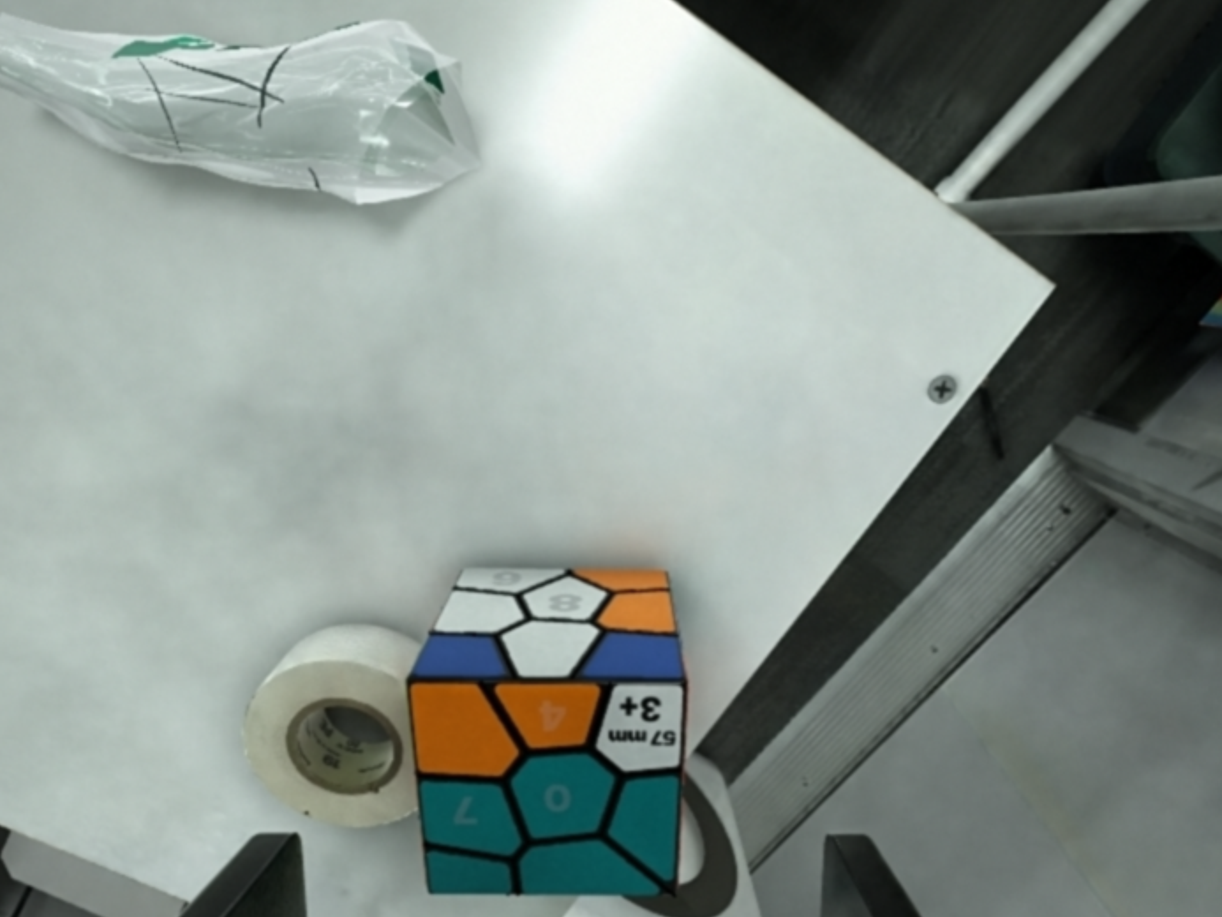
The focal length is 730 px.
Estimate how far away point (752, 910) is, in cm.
88.0
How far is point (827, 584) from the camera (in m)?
1.084
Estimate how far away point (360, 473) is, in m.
0.190
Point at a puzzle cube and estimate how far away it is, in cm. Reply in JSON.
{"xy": [573, 785], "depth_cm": 15.4}
